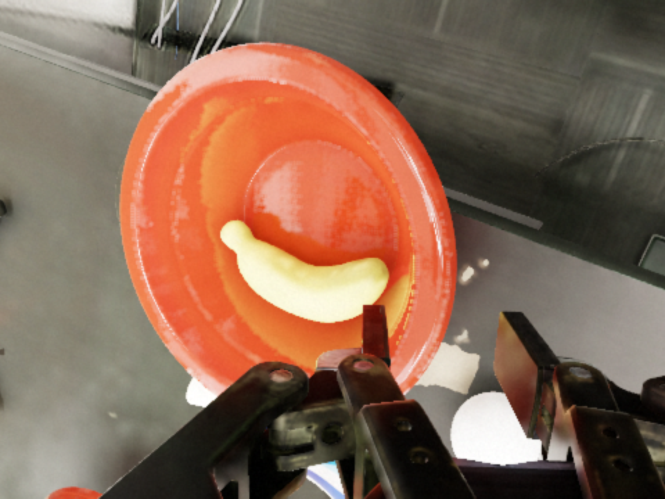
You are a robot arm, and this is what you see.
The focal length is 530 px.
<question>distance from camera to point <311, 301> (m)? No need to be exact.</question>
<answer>around 0.26 metres</answer>
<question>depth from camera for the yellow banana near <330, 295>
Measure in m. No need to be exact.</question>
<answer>around 0.25 metres</answer>
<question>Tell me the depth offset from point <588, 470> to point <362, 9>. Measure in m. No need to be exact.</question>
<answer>around 0.90 metres</answer>
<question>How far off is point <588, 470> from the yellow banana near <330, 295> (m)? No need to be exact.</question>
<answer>around 0.18 metres</answer>
